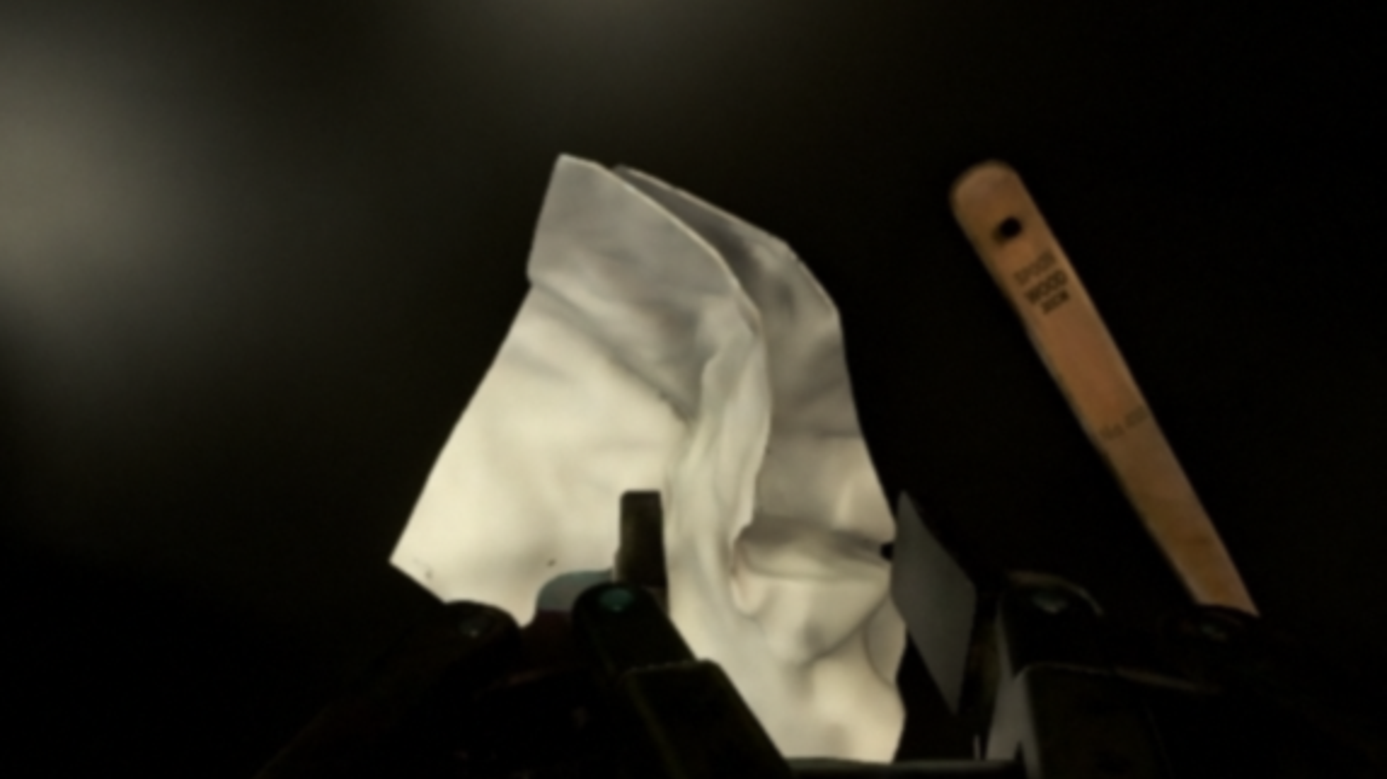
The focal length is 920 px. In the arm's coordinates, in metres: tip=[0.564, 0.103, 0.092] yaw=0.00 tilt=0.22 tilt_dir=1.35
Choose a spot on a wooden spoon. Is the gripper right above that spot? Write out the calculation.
Wooden spoon: pixel (1126, 443)
Going straight down, the gripper lands at: (702, 457)
Offset right in the picture: about 0.132 m
Offset up in the picture: about 0.002 m
Picture right, in the arm's axes = (cos(yaw), sin(yaw)) = (cos(0.00), sin(0.00)) = (1.000, 0.000)
Picture up, in the arm's axes = (-sin(yaw), cos(yaw)) = (0.000, 1.000)
Move = offset right * picture right + offset up * picture up = 0.132 * (1.000, 0.000) + 0.002 * (0.000, 1.000) = (0.132, 0.002) m
New position = tip + move = (0.564, 0.103) + (0.132, 0.002) = (0.696, 0.105) m
Length of the move = sqrt(0.132^2 + 0.002^2) = 0.132 m
Lined up (within 0.02 m)? 0.132 >= 0.02, so no
